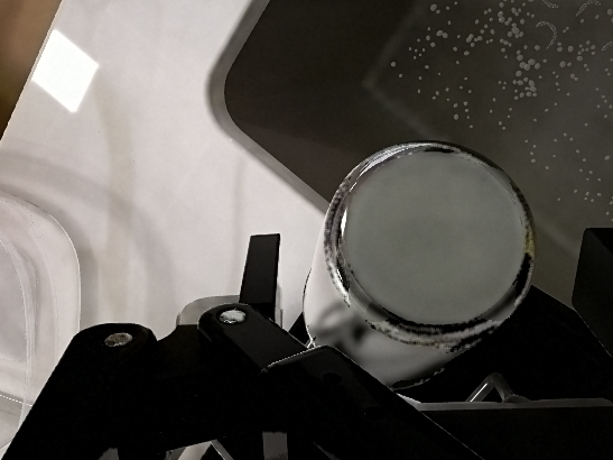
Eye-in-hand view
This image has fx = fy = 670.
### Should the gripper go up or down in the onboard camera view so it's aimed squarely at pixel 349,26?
up

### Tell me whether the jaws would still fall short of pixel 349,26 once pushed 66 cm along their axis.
No.

